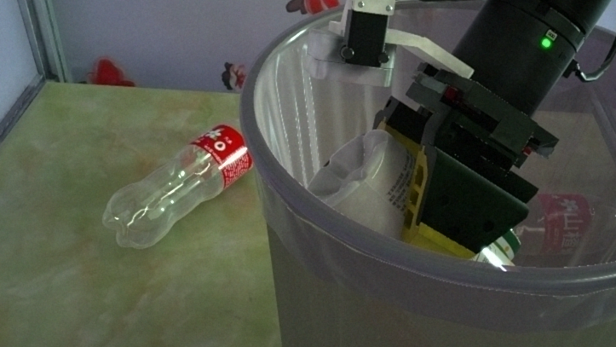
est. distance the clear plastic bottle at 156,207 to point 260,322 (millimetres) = 145
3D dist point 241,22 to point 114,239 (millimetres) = 361
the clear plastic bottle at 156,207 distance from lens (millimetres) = 636
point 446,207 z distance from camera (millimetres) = 325
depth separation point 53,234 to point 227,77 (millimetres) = 275
